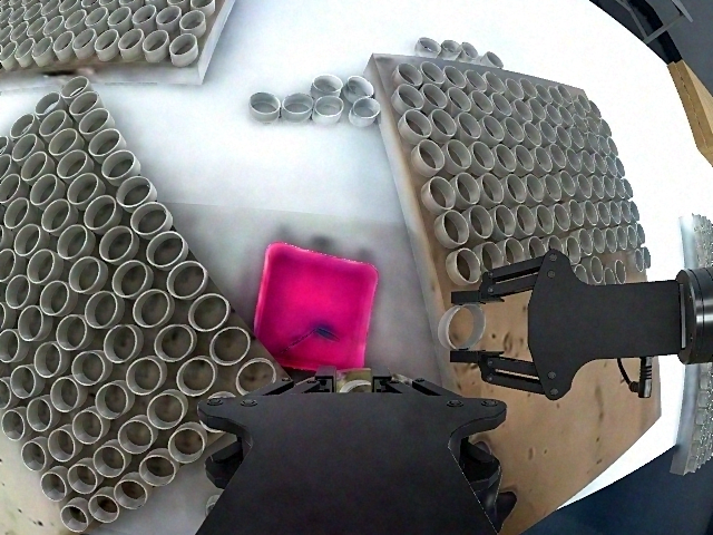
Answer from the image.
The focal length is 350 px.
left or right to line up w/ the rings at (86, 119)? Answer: Looks like left.
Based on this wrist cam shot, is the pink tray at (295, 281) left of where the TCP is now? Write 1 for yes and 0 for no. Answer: 1
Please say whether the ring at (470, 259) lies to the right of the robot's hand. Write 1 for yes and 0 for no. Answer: 1
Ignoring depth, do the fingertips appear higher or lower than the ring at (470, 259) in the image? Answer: In the image, the fingertips appear lower than the ring at (470, 259).
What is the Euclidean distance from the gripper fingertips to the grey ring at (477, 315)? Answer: Around 12.1 cm to the grey ring at (477, 315).
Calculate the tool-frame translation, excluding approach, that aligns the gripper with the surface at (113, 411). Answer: Shift 20.5 cm left and 6.4 cm down.
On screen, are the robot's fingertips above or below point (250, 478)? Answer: In the picture, the robot's fingertips are above point (250, 478).
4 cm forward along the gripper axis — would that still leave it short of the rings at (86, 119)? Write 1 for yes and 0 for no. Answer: 1
